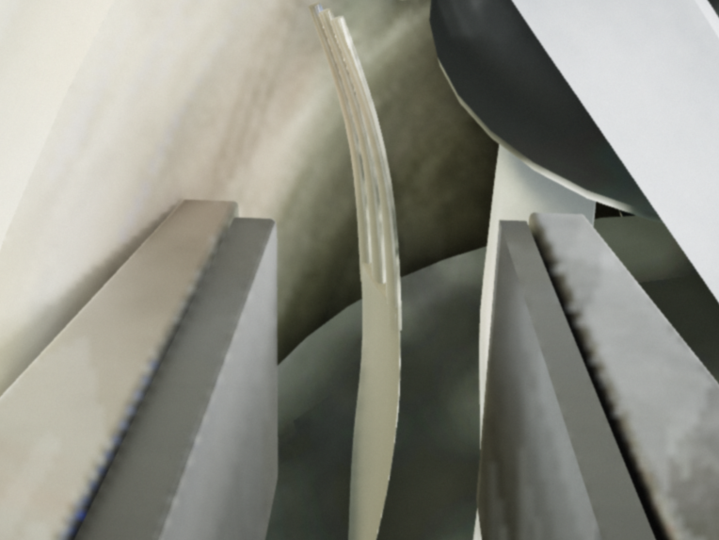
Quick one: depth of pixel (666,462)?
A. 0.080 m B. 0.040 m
B
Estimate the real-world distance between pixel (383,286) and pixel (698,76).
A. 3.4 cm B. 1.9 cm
A
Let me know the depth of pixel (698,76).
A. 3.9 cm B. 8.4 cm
B
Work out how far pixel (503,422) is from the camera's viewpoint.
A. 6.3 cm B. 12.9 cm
A
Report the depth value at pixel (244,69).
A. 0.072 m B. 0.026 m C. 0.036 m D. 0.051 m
A
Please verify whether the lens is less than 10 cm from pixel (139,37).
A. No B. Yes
B
